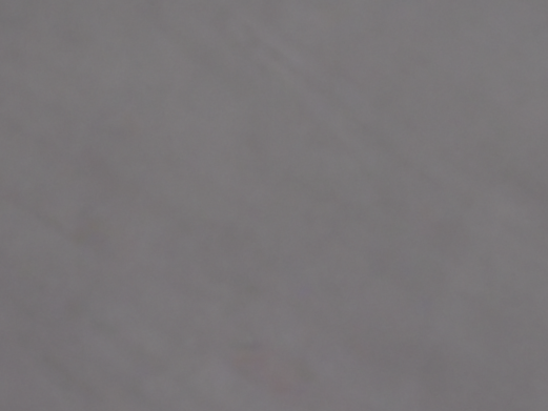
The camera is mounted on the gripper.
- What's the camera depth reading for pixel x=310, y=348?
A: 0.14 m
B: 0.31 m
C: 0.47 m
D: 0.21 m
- D: 0.21 m
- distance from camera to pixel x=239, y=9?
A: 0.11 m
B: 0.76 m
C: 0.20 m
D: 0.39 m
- C: 0.20 m
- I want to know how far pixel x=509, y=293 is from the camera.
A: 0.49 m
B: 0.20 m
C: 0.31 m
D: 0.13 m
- B: 0.20 m
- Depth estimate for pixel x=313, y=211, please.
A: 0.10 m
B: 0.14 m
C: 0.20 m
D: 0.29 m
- C: 0.20 m
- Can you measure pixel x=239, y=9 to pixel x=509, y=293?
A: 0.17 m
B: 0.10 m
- B: 0.10 m
